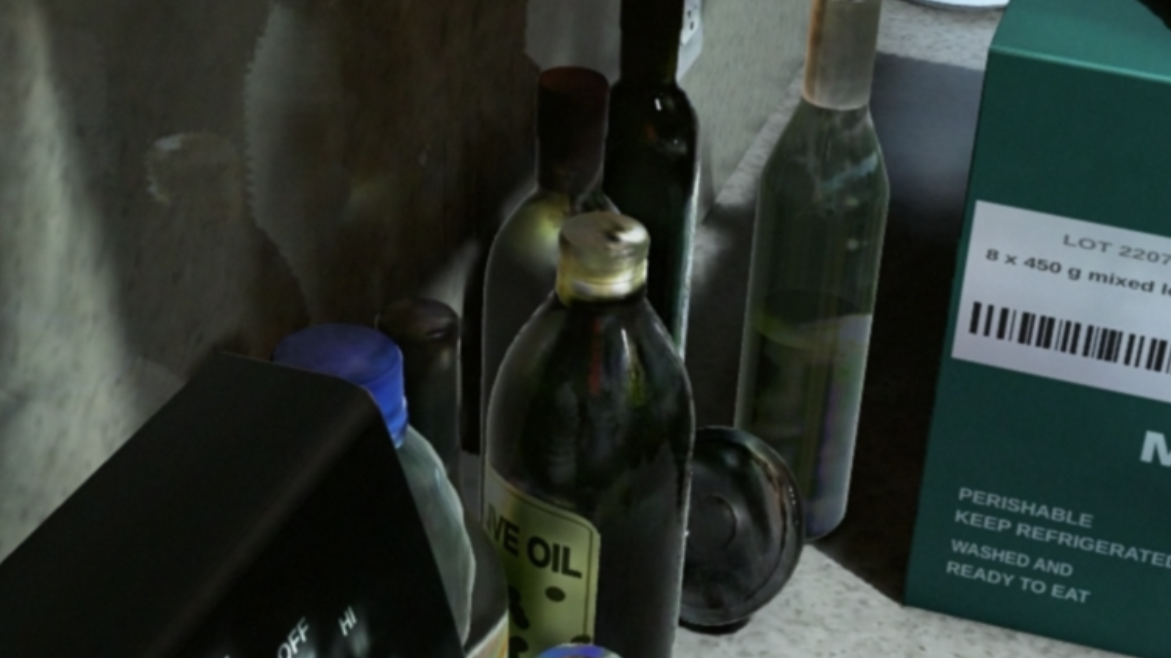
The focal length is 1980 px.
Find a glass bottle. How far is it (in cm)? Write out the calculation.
Pixel: (806, 304)
Edge pixels: (751, 255), (878, 271)
Size in the image = sqrt((878 - 751)**2 + (271 - 255)**2) = 128 px
Real size ~ 6.1 cm
Depth = focal length * real size / size in the image = 1980 * 6.1 / 128 = 94.4 cm
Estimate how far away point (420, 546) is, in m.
0.514
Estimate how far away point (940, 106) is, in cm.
149.7
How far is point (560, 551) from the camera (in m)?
0.775
